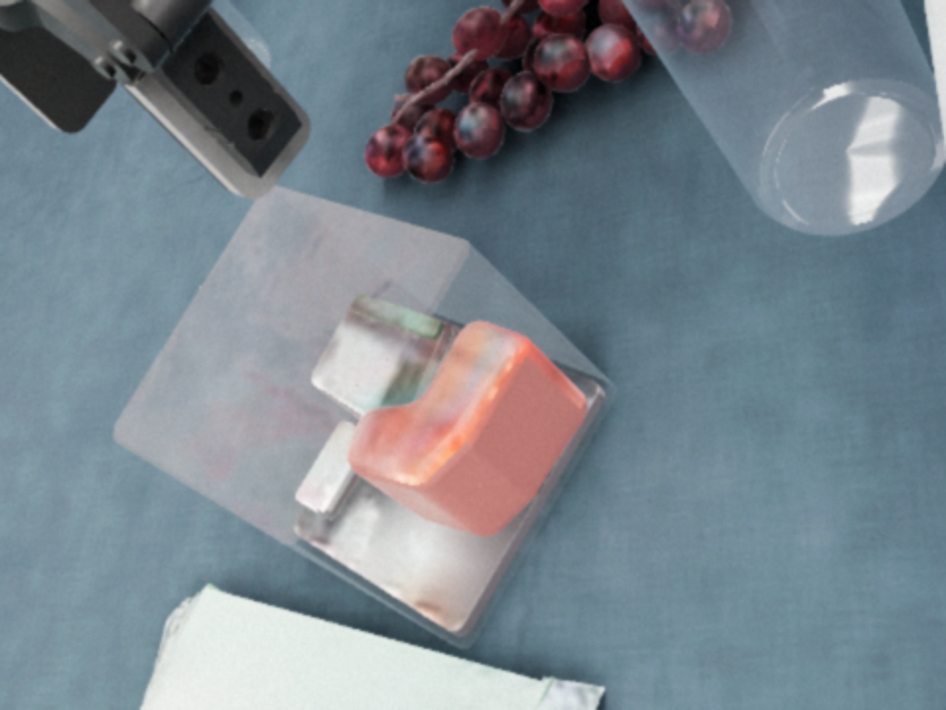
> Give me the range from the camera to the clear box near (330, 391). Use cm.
The camera is 31.7 cm from the clear box near (330, 391).
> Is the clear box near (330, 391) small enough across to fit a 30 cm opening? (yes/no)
yes
